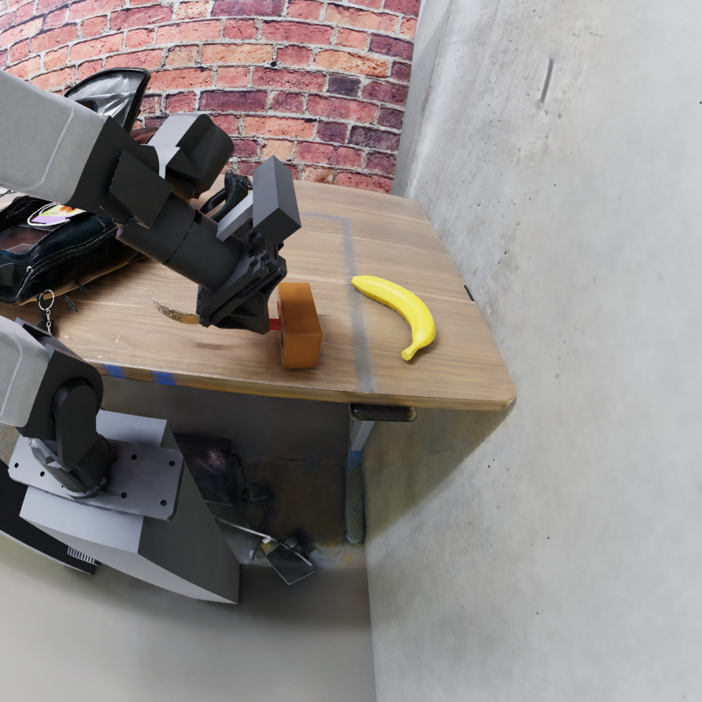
Now determine: point (73, 426) or the orange brick block seen at (290, 310), which is farther from the camera? Tell me briefly. The orange brick block seen at (290, 310), I'd say.
depth from camera for the yellow banana seen at (417, 317)
Tell me briefly. 463 millimeters, roughly.
Between point (607, 632) and point (59, 319), what's closest to the camera? Tell me briefly. Should be point (607, 632).
